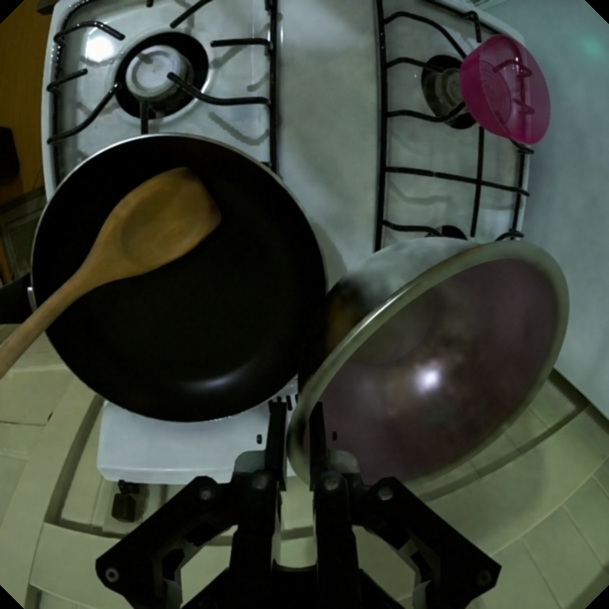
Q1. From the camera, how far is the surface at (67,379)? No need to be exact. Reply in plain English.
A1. From the viewpoint of this photo, the surface at (67,379) is 63cm away.

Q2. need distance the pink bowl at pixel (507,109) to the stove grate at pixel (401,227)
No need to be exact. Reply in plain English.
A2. The distance separating the pink bowl at pixel (507,109) and the stove grate at pixel (401,227) is roughly 21cm.

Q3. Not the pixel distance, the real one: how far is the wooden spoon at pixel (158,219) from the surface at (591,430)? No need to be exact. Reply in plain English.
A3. The vector from the wooden spoon at pixel (158,219) to the surface at (591,430) has a length of 63cm.

